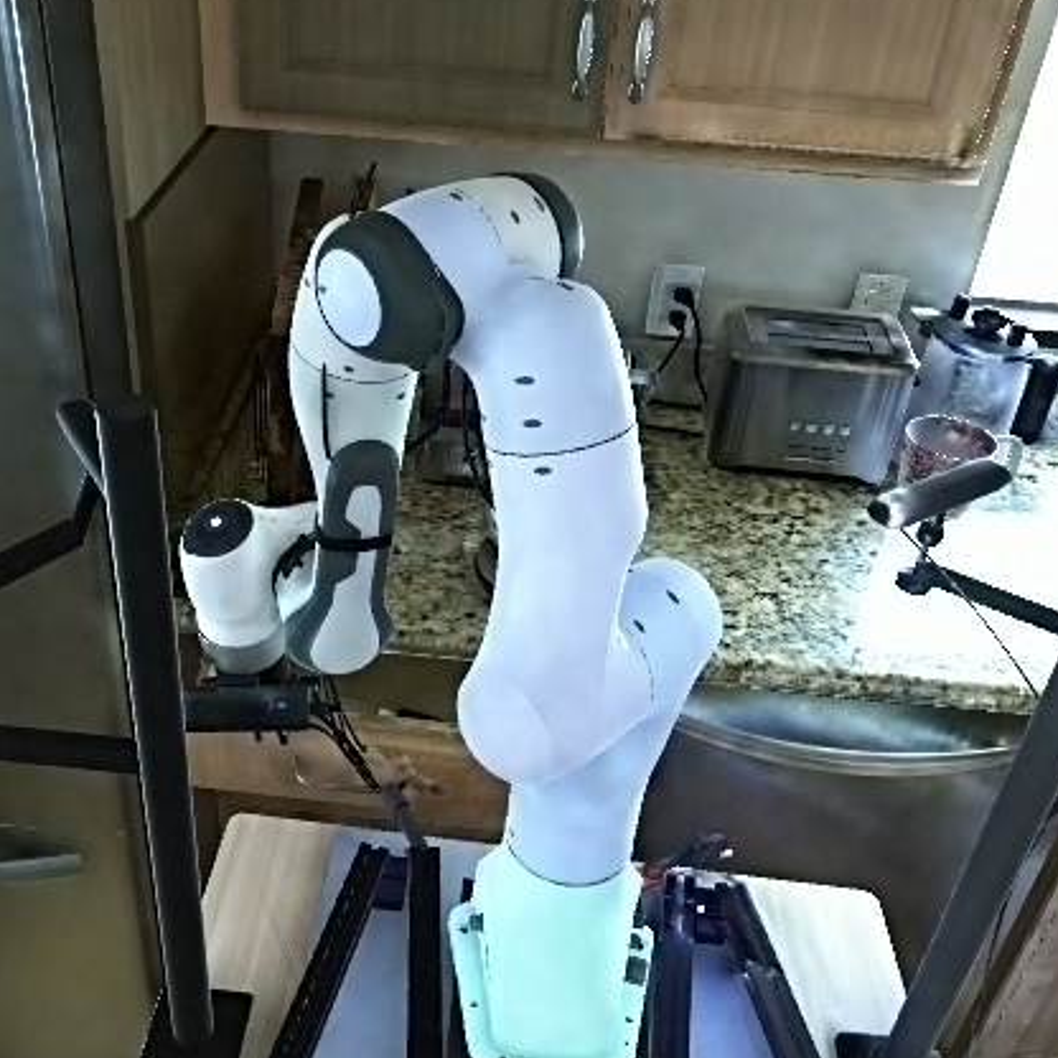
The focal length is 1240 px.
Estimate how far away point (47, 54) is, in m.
1.025
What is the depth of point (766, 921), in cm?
123.1
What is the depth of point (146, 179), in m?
1.257
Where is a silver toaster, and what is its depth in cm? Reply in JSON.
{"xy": [802, 380], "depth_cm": 168.0}
